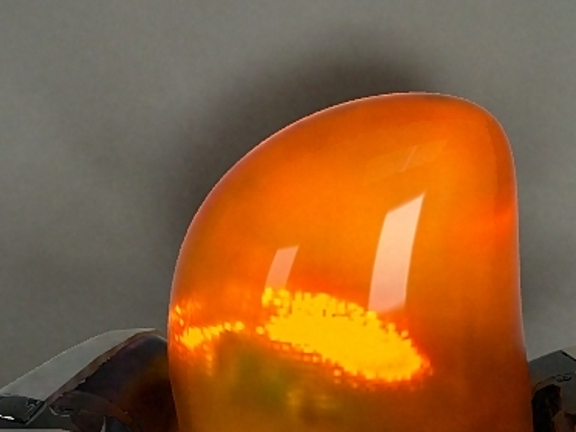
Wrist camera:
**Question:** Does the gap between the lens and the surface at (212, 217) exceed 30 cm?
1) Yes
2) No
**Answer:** 2)

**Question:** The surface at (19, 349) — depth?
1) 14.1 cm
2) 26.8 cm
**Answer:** 2)

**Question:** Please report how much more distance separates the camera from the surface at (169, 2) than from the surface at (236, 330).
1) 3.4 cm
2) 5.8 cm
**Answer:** 1)

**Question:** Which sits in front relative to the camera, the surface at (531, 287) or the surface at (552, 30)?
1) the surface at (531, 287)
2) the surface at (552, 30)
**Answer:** 2)

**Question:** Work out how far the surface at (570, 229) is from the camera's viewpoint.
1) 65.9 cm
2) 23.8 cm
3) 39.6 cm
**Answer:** 2)

